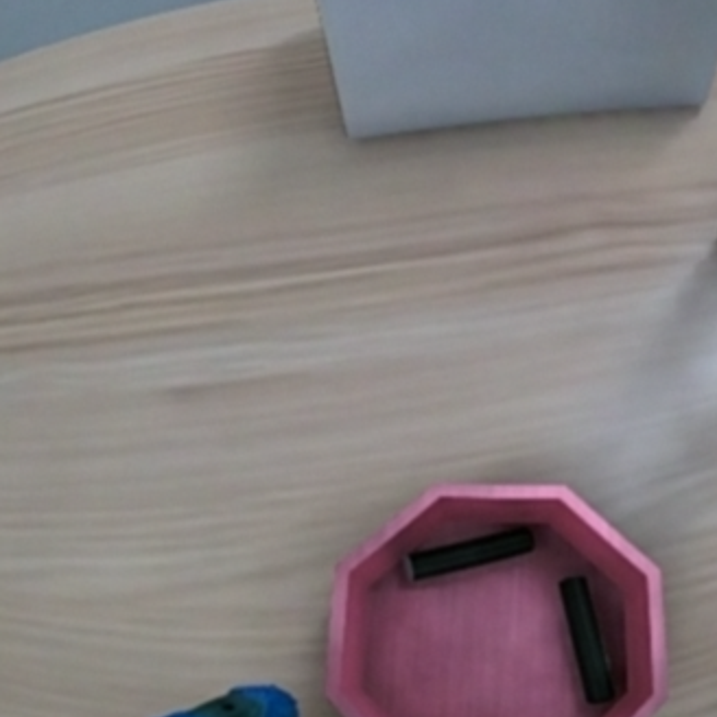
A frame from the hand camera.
The picture puts the spot at x=121, y=475 at a depth of 16.8cm.
For the spot at x=466, y=14 versus the spot at x=154, y=156, closer to the camera is the spot at x=466, y=14.
Straight-line distance, the spot at x=466, y=14 to the spot at x=497, y=438: 13.6cm.
By my estimate, the spot at x=652, y=55 is 18.5cm from the camera.
Depth comparison of the spot at x=497, y=438 and the spot at x=73, y=394: the farther is the spot at x=73, y=394.
